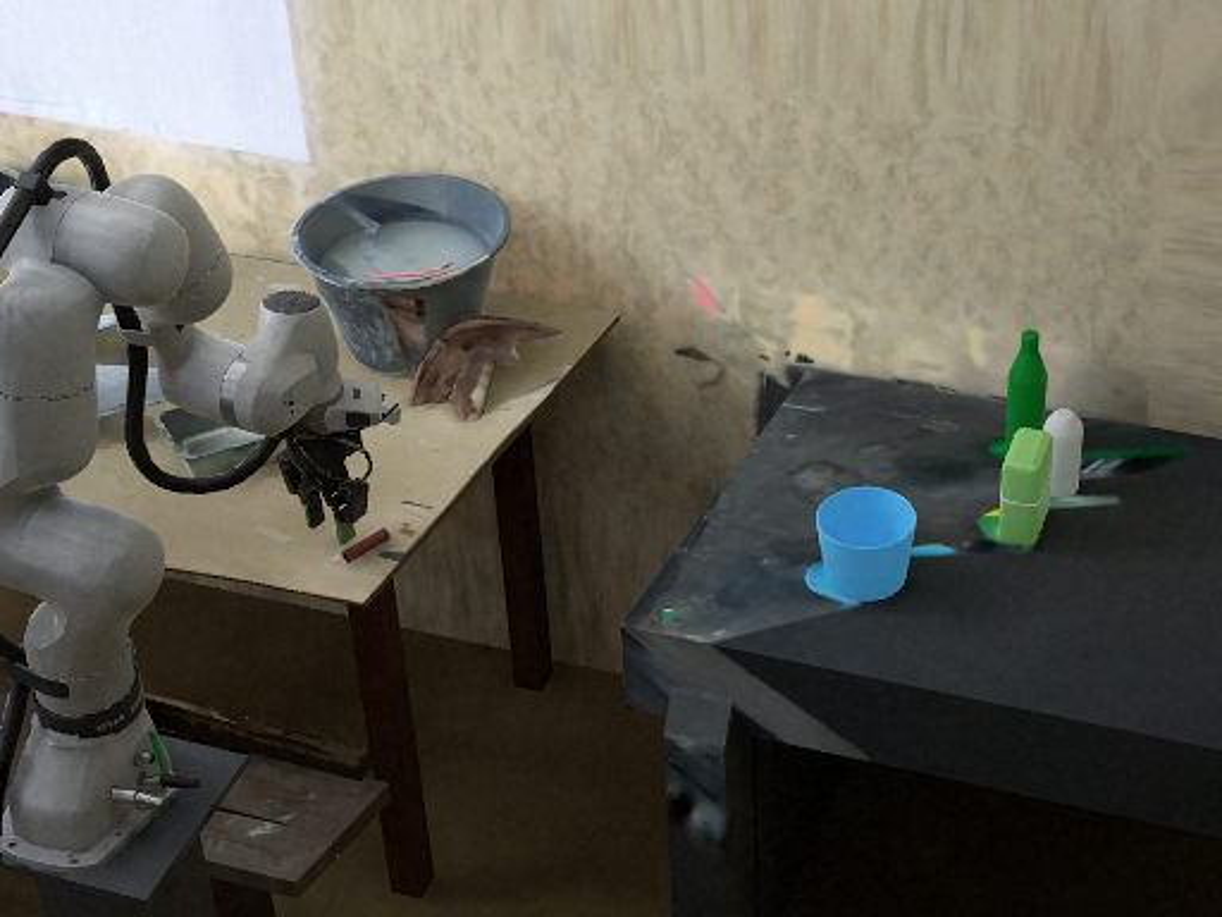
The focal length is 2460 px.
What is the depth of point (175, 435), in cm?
332.2
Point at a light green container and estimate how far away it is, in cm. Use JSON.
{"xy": [1020, 485], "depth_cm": 306.4}
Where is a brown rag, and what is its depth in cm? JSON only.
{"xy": [459, 349], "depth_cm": 338.2}
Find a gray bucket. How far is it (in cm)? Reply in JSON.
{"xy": [380, 268], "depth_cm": 341.8}
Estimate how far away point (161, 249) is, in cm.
247.9
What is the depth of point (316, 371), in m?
2.891
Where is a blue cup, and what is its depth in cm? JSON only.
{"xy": [869, 519], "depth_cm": 311.2}
